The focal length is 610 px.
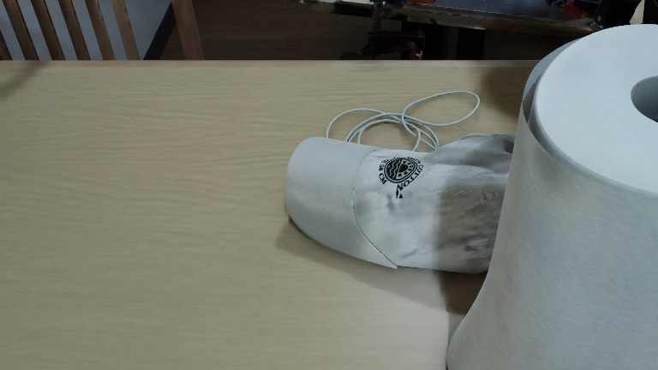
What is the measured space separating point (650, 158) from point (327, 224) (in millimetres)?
361

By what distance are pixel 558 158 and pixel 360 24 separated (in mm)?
2195

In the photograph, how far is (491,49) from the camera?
87.14 inches

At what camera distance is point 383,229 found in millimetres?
573

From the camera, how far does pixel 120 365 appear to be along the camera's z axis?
0.54 meters

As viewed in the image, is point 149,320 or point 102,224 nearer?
point 149,320

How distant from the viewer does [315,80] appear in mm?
825

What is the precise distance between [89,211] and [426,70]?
18.35 inches

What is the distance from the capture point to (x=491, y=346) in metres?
0.42

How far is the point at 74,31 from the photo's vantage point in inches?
40.66

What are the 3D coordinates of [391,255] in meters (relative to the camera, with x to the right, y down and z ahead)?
(0.060, 0.068, 0.582)

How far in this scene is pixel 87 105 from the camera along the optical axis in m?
0.81

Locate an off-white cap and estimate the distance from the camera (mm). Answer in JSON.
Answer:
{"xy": [351, 179], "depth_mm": 585}

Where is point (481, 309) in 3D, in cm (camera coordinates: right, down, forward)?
(10.8, 8.9, 43.2)

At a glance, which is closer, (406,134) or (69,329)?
(69,329)

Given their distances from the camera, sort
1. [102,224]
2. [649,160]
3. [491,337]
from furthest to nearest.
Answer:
[102,224] > [491,337] > [649,160]

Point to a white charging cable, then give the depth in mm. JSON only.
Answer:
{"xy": [436, 143], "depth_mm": 716}

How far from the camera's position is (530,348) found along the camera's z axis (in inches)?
14.85

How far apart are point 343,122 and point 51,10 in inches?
44.37
